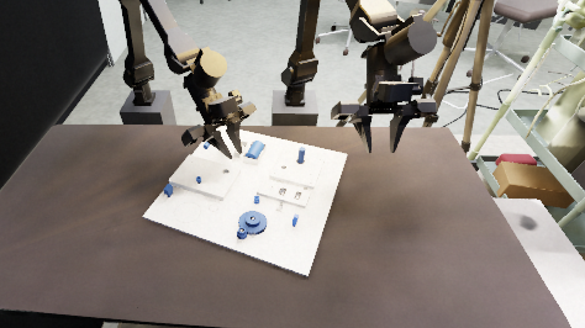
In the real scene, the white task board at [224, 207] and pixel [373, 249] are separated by 32.6cm, point to point.
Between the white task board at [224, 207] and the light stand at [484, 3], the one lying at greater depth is the light stand.
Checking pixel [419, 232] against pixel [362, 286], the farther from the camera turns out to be pixel [419, 232].
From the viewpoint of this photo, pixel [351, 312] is 57.5cm away.
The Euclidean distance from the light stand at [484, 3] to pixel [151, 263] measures 106.0cm.
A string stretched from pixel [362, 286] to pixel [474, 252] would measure 24.6cm.
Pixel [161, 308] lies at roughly 52.8cm from the camera.
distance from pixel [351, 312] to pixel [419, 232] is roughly 24.7cm
